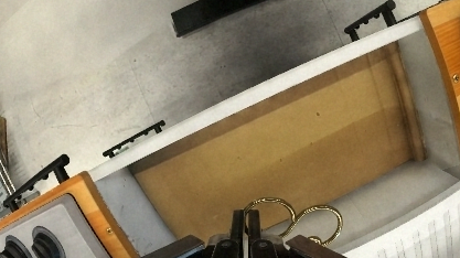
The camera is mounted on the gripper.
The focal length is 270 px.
Robot self-check: advance 8.6 centimeters in gripper direction; still short of the black bar handle at x=386, y=12?
A. Yes B. No
Answer: A
In which direction and by how much should the end effector translate sideways to align with the black bar handle at x=386, y=12?
A. left by 19.3 centimeters B. right by 19.3 centimeters
Answer: B
The stove knob at x=11, y=251 — left of the gripper or not?
A. No B. Yes
Answer: B
With 3 centimeters more along my pointing direction, would I still be short of the stove knob at x=11, y=251?
A. No B. Yes
Answer: A
For alignment with the stove knob at x=11, y=251, how much vertical motion in the tool frame does the gripper need?
A. up by 9.3 centimeters B. down by 9.3 centimeters
Answer: B
Which vertical adjustment, up or down in the camera picture, aims the jaws straight at the black bar handle at x=386, y=12?
A. down B. up
Answer: B
